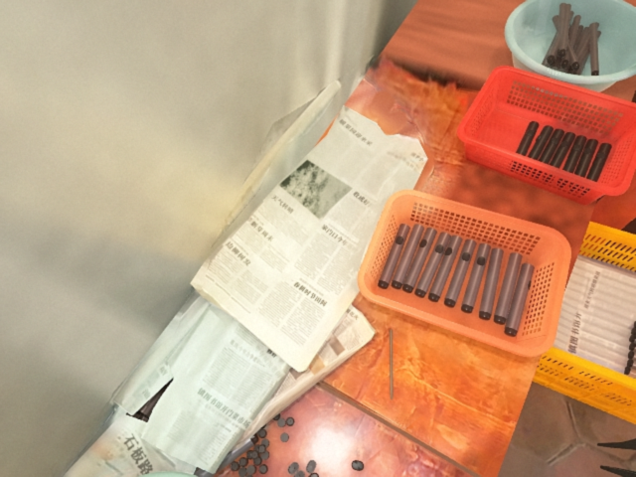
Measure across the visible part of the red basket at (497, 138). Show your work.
Real size ≈ 24.0 cm
Opposite edges: (535, 186), (565, 82)
Apparent size = sqrt((565 - 535)^2 + (186 - 82)^2) = 108 px
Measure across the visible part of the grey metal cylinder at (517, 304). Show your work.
Real size ≈ 14.6 cm
Opposite edges: (509, 336), (529, 264)
Apparent size = sqrt((529 - 509)^2 + (336 - 264)^2) = 75 px
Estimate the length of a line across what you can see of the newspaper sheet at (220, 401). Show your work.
Real size ≈ 17.9 cm
Opposite edges: (168, 363), (250, 424)
Apparent size = sqrt((250 - 168)^2 + (424 - 363)^2) = 102 px
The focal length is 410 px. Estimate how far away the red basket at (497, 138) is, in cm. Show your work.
Distance = focal length * real size / apparent size = 410 * 24.0 / 108 = 91.1 cm
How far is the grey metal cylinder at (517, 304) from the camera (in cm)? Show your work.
Distance = focal length * real size / apparent size = 410 * 14.6 / 75 = 79.8 cm
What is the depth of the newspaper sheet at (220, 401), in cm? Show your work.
Distance = focal length * real size / apparent size = 410 * 17.9 / 102 = 72.0 cm
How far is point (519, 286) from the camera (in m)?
0.766
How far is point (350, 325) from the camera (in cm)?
77.6
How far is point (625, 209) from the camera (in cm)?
118.3
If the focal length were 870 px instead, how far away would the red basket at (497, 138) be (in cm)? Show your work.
Distance = focal length * real size / apparent size = 870 * 24.0 / 108 = 193.3 cm
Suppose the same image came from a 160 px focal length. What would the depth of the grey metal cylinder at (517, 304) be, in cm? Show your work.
Distance = focal length * real size / apparent size = 160 * 14.6 / 75 = 31.1 cm
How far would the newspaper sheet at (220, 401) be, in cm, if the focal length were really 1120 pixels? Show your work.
Distance = focal length * real size / apparent size = 1120 * 17.9 / 102 = 196.5 cm
